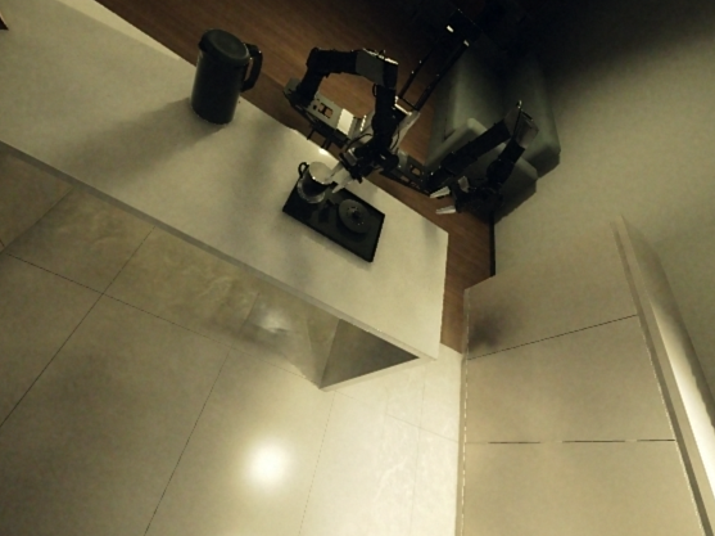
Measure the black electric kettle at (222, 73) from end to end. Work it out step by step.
Real span ≈ 25.3 cm
Opposite edges: (204, 119), (237, 37)
Span in the image = √((237 − 204)² + (119 − 37)²) = 88 px
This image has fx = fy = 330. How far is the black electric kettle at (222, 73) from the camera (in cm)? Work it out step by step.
Depth = focal length × real span ÷ span in the image = 330 × 25.3 ÷ 88 = 94.9 cm
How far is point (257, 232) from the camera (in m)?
1.001
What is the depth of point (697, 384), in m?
1.427
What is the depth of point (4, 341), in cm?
125.9
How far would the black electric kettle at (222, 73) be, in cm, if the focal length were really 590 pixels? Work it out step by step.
Depth = focal length × real span ÷ span in the image = 590 × 25.3 ÷ 88 = 169.6 cm
